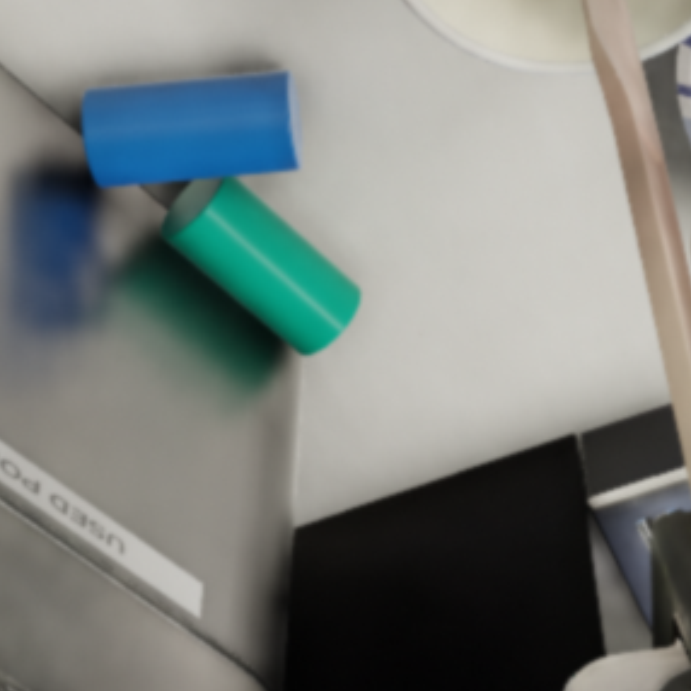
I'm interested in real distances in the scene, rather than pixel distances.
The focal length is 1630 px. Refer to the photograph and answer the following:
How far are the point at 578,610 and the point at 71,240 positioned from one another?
0.191m

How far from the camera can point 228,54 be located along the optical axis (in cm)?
49.5

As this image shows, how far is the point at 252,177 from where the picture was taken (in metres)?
0.519

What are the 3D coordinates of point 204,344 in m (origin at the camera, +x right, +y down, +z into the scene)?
(-0.042, 0.000, 0.492)

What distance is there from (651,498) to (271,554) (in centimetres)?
14.8

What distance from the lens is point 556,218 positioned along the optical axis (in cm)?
52.4

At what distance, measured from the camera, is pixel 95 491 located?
1.341 ft

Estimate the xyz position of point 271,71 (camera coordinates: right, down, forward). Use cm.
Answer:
(-2.1, -8.0, 48.7)

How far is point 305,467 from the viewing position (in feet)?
1.929

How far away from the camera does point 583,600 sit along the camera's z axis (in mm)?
508

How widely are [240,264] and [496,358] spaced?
10.4 cm

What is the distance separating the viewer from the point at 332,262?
52.4cm

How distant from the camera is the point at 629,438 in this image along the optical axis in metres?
0.558
